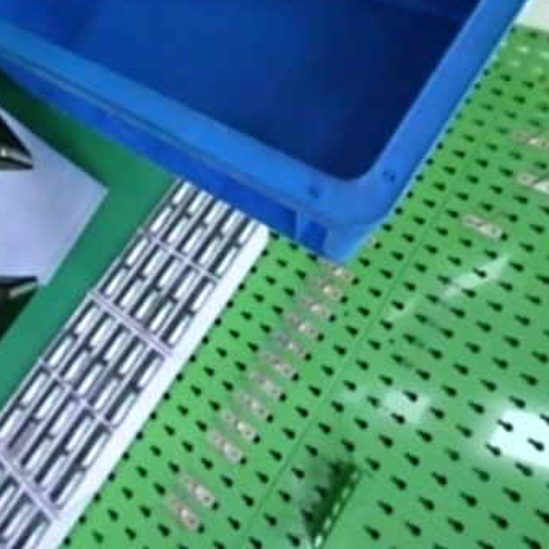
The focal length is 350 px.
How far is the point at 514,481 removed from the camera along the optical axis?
30.70 inches

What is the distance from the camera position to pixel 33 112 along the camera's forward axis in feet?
1.11

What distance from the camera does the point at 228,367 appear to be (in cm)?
78.6

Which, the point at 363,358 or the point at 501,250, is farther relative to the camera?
the point at 501,250

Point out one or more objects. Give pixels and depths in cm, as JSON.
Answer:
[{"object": "white drawer cabinet", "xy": [184, 299], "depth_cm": 66.3}]

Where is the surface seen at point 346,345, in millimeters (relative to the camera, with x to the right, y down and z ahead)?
(124, 141, 817)

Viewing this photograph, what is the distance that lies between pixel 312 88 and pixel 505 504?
0.80 metres

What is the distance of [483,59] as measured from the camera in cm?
19.0

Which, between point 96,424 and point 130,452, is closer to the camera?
point 96,424

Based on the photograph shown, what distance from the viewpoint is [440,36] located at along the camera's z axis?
0.30 m

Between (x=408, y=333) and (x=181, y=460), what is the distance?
0.54 metres

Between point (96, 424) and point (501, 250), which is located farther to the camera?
point (501, 250)

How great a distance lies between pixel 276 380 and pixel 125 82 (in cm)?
68.9

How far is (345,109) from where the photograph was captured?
296mm

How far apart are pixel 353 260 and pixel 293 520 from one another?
0.54m

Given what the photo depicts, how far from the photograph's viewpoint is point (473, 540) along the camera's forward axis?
2.464ft

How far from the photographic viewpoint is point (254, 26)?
0.31 meters

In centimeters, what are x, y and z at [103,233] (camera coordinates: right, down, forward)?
(-33.4, -8.1, 59.3)
